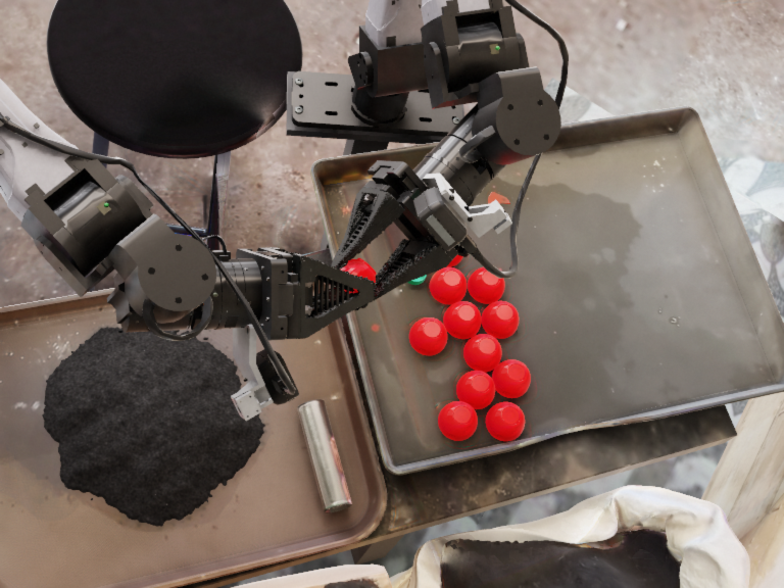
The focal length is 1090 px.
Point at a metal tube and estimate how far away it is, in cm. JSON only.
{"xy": [336, 498], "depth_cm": 106.0}
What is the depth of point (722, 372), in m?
1.208
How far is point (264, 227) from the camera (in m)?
1.655
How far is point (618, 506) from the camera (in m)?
1.137
